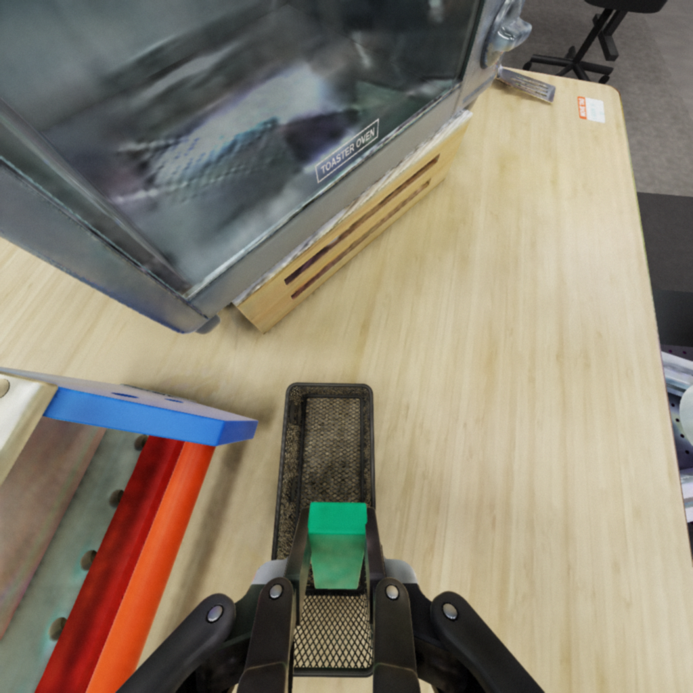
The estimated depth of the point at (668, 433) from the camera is 213 mm.
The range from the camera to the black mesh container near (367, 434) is 172 mm.
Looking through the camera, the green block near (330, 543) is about 117 mm away.
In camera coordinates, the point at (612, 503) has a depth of 196 mm.
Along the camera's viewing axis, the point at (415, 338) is 236 mm out.
